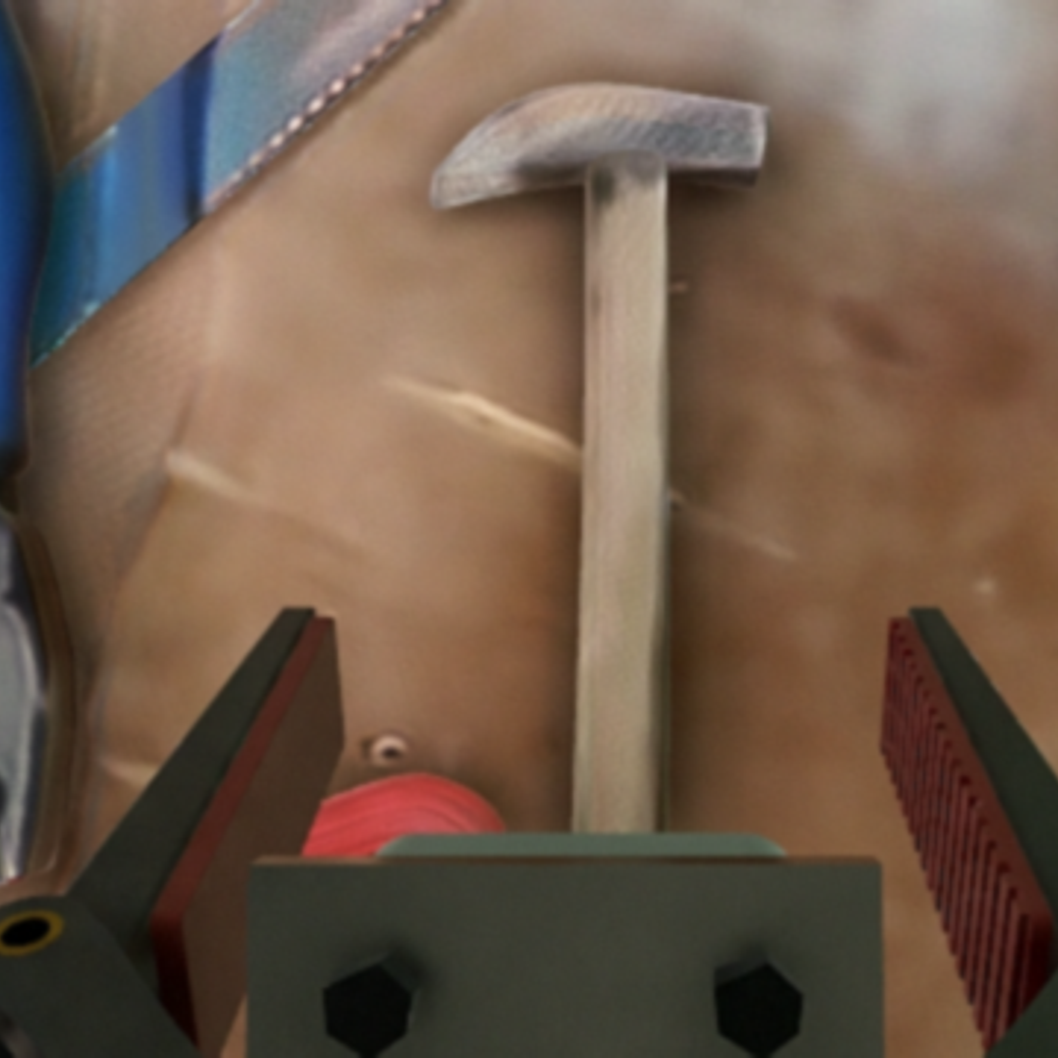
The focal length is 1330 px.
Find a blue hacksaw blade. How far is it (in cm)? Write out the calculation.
Location: (257, 74)
Edge pixels: (152, 89), (237, 186)
Apparent span = √((237 − 152)² + (186 − 89)²) = 129 px
True span ≈ 2.7 cm
Depth = focal length × true span / apparent span = 1330 × 2.7 / 129 = 27.8 cm
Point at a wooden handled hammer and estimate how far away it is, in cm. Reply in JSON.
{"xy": [624, 318], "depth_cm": 25.9}
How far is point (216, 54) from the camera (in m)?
0.28
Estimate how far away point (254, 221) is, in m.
0.28
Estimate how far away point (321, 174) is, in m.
0.28
